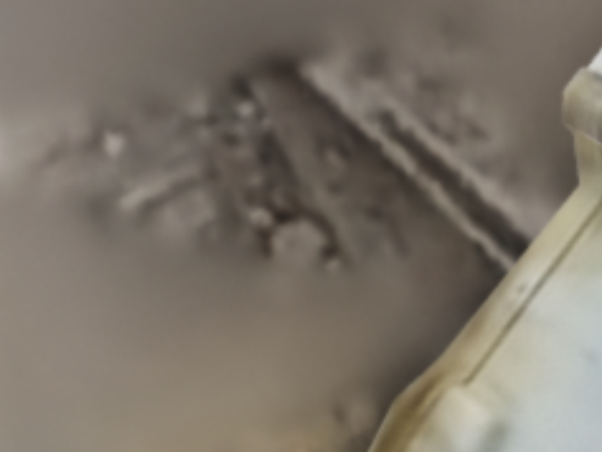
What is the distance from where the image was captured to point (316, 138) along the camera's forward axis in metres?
0.91

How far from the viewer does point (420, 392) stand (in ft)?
2.86

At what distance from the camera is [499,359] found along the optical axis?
2.838ft

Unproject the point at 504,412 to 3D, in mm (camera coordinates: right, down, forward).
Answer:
(31, 28, 861)

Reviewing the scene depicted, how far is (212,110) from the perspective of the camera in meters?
0.92

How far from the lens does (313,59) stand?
0.92m

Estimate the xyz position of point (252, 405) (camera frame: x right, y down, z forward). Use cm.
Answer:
(-0.8, 2.8, 90.1)

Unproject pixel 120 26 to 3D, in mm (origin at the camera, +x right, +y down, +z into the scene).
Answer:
(-29, -32, 921)

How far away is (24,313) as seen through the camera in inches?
35.74

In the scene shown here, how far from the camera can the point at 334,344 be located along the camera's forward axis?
0.90 meters

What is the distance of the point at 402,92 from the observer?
915 mm

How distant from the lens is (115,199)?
91.3 cm

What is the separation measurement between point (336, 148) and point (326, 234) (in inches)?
0.57
